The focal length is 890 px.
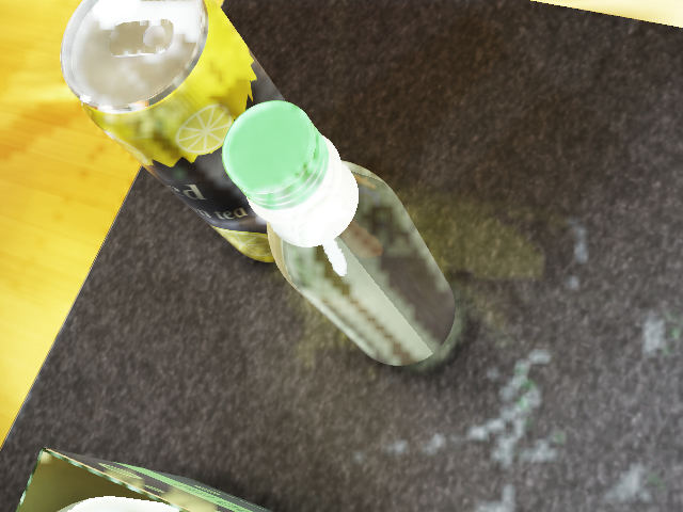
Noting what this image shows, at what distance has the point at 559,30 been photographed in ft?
1.370

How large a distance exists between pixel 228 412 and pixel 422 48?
7.78 inches

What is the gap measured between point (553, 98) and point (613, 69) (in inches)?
1.13

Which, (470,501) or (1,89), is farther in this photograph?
(1,89)

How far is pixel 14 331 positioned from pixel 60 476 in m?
1.127

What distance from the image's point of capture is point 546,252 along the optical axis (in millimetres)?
383

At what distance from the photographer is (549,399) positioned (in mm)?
362

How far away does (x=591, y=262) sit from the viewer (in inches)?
14.81

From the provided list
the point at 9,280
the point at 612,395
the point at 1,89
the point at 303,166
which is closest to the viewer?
the point at 303,166

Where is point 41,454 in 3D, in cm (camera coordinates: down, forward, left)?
(6.5, 28.9, 9.9)

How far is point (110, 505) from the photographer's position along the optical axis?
278mm

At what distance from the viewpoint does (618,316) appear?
366 millimetres

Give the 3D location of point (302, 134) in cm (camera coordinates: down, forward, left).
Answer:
(-3.3, 23.9, 1.0)

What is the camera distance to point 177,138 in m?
0.300

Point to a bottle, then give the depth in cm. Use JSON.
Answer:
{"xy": [270, 137], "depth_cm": 24.2}

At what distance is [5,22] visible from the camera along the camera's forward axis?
62.33 inches

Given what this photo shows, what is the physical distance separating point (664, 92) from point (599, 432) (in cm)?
15.2

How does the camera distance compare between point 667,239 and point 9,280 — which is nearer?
point 667,239
